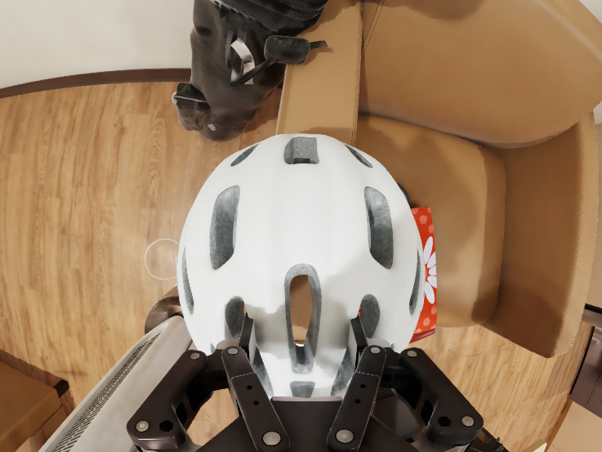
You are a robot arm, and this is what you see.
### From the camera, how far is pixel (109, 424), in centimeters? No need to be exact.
25 cm

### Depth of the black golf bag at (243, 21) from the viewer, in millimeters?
339 mm

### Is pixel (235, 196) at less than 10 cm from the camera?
no

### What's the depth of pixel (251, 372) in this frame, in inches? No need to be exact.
5 in

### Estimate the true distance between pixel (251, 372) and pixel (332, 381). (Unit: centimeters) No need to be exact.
8 cm

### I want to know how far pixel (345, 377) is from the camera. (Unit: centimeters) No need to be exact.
18 cm

